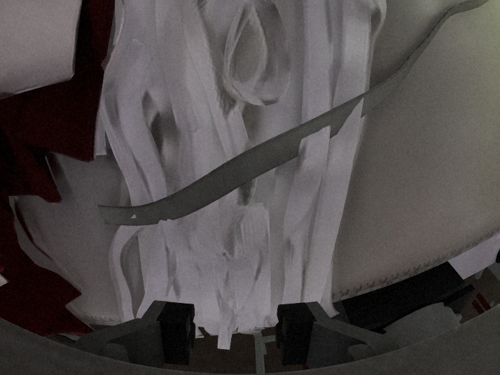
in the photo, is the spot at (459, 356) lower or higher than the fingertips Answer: In the photo, the spot at (459, 356) appears lower than the fingertips.
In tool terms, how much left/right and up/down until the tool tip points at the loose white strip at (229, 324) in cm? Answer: The offset is 0.3 cm to the left and 3.3 cm down.
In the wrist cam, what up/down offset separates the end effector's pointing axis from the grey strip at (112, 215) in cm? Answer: Nudge it 3.6 cm up.
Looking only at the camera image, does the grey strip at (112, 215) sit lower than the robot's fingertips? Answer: No.
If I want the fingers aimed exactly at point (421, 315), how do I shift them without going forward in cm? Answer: Go 17.4 cm to the right and 6.9 cm down.
